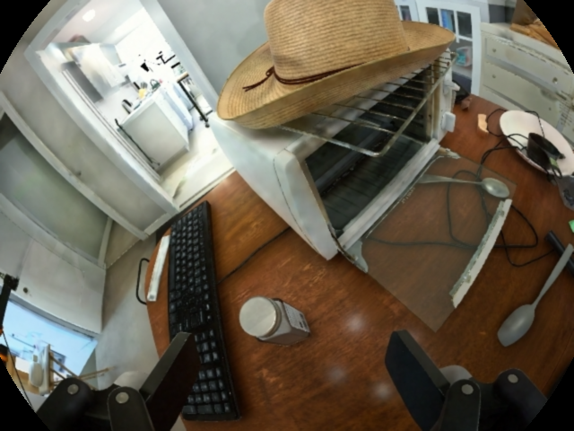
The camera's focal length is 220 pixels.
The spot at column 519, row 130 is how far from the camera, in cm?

roughly 27.9 centimeters

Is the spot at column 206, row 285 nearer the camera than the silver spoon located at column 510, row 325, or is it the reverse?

the silver spoon located at column 510, row 325

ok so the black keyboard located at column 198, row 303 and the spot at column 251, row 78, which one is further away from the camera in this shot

the black keyboard located at column 198, row 303

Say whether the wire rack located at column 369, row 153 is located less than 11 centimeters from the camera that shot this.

no

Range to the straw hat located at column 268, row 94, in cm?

roughly 23.6 centimeters

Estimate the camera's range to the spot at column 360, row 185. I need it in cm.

roughly 34.7 centimeters

